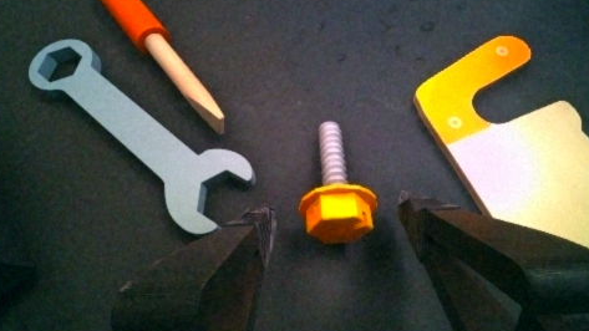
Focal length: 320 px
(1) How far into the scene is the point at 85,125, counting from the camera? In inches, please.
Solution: 7.5 in.
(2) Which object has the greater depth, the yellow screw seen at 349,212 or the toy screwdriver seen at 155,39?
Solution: The toy screwdriver.
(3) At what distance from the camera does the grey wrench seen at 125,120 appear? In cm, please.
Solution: 17.7 cm.
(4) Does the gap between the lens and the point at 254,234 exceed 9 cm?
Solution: Yes.
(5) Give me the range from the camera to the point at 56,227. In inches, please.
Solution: 6.5 in.
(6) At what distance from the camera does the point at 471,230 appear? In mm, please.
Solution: 89 mm.
